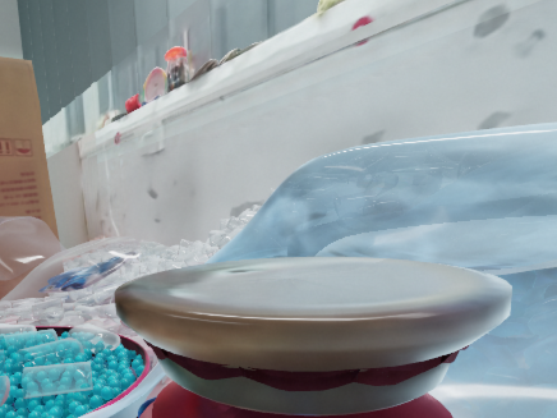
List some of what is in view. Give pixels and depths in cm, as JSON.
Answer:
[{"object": "clear tube", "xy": [46, 375], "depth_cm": 28.7}]

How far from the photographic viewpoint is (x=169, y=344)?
0.049 m

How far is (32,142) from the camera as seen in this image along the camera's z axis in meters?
0.902

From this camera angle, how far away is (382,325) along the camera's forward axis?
0.045 metres

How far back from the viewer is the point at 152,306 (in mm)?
51

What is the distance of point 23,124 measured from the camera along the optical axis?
0.894 meters

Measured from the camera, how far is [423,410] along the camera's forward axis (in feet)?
0.226

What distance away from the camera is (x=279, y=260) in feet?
0.304
